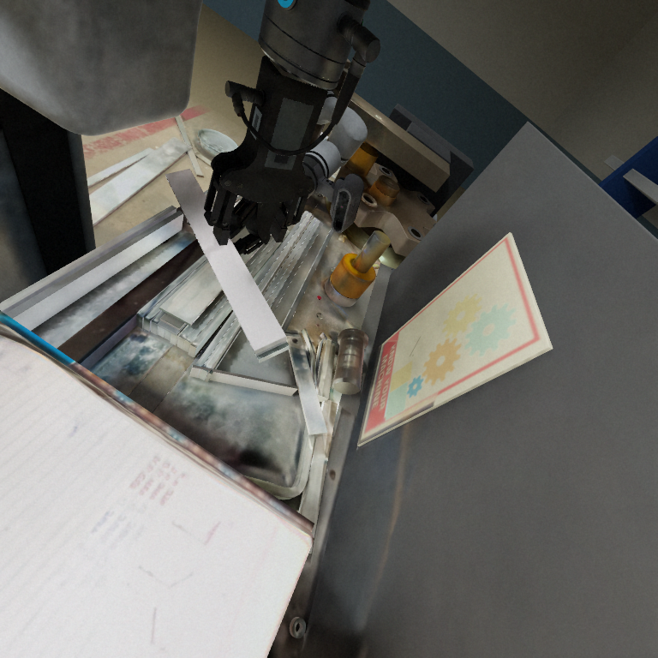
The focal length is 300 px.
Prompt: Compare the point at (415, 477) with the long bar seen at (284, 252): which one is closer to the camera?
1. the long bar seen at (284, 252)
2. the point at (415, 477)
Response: 2

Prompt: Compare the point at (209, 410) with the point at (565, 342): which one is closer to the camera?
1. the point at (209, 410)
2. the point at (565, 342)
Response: 2

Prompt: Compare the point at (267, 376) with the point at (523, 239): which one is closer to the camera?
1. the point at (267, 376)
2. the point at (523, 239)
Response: 2

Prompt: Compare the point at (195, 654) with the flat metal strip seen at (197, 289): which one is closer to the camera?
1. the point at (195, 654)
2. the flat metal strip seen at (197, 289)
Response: 1

